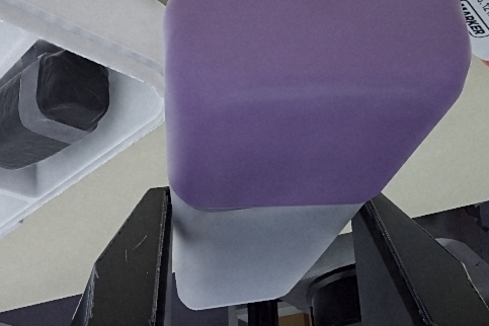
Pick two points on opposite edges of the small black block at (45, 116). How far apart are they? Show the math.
Physical span ≈ 2.2 cm
Edges: (6, 83), (77, 142)
Span in pixels = √((77 - 6)² + (142 - 83)²) = 92 px
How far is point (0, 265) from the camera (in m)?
0.28
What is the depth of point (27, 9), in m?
0.11
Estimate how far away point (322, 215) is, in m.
0.09
